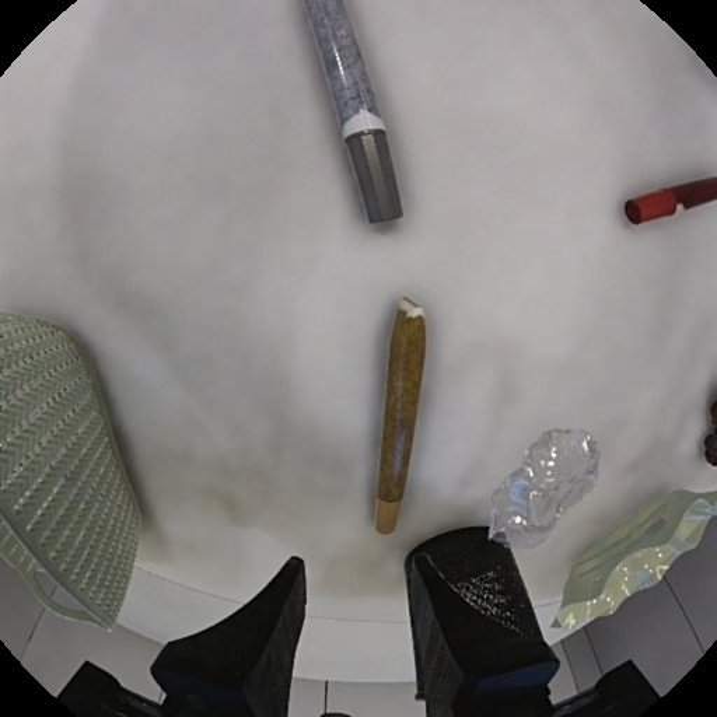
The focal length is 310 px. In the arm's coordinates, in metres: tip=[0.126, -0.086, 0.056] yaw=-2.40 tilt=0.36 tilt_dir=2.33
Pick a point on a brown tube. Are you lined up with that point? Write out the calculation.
Brown tube: pixel (392, 461)
Where the gripper would land: (357, 479)
Offset right in the picture ≈ 0.016 m
Offset up in the picture ≈ 0.026 m
Picture right, in the arm's axes = (cos(yaw), sin(yaw)) = (cos(-2.40), sin(-2.40)) = (-0.737, -0.675)
Picture up, in the arm's axes = (-sin(yaw), cos(yaw)) = (0.675, -0.737)
Move = offset right × picture right + offset up × picture up = 0.016 × (-0.737, -0.675) + 0.026 × (0.675, -0.737) = (0.006, -0.030) m
Goal = tip + move = (0.126, -0.086) + (0.006, -0.030) = (0.132, -0.116) m
Length of the move = √(0.006² + (-0.030)²) = 0.031 m
Lined up (within 0.02 m)? 0.031 ≥ 0.02, so no
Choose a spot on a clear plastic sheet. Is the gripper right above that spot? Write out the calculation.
Clear plastic sheet: pixel (548, 460)
Where the gripper would land: (357, 479)
Offset right in the picture ≈ 0.097 m
Offset up in the picture ≈ 0.021 m
Picture right, in the arm's axes = (cos(yaw), sin(yaw)) = (cos(-2.40), sin(-2.40)) = (-0.737, -0.675)
Picture up, in the arm's axes = (-sin(yaw), cos(yaw)) = (0.675, -0.737)
Move = offset right × picture right + offset up × picture up = 0.097 × (-0.737, -0.675) + 0.021 × (0.675, -0.737) = (-0.057, -0.081) m
Goal = tip + move = (0.126, -0.086) + (-0.057, -0.081) = (0.069, -0.167) m
Length of the move = √((-0.057)² + (-0.081)²) = 0.099 m
Lined up (within 0.02 m)? 0.099 ≥ 0.02, so no
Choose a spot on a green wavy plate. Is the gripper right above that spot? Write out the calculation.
Green wavy plate: pixel (615, 579)
Where the gripper would land: (357, 479)
Offset right in the picture ≈ 0.317 m
Offset up in the picture ≈ -0.217 m
Picture right, in the arm's axes = (cos(yaw), sin(yaw)) = (cos(-2.40), sin(-2.40)) = (-0.737, -0.675)
Picture up, in the arm's axes = (-sin(yaw), cos(yaw)) = (0.675, -0.737)
Move = offset right × picture right + offset up × picture up = 0.317 × (-0.737, -0.675) + (-0.217) × (0.675, -0.737) = (-0.380, -0.054) m
Goal = tip + move = (0.126, -0.086) + (-0.380, -0.054) = (-0.254, -0.140) m
Length of the move = √((-0.380)² + (-0.054)²) = 0.384 m
Lined up (within 0.02 m)? 0.384 ≥ 0.02, so no
